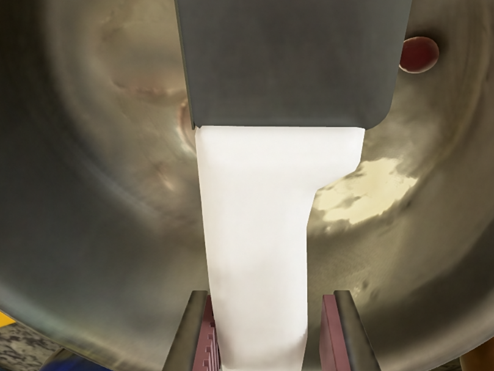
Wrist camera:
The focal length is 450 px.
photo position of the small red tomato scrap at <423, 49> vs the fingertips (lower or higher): Higher.
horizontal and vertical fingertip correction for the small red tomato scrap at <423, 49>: 3 in right; 2 in up.
